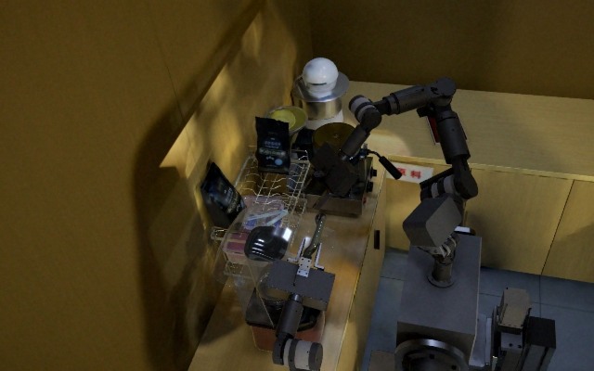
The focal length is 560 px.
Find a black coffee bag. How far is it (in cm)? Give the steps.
Location: (266, 158)
Endpoints: (257, 145), (290, 146)
Size in the image = sqrt((290 - 257)^2 + (146 - 145)^2) = 33 px
Actual size: about 11.9 cm
Depth = focal length * actual size / size in the image = 560 * 11.9 / 33 = 201.9 cm
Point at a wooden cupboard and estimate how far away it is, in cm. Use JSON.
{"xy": [367, 291], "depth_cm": 233.0}
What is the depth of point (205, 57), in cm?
166.3
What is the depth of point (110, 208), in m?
1.29
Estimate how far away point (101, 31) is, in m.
1.17
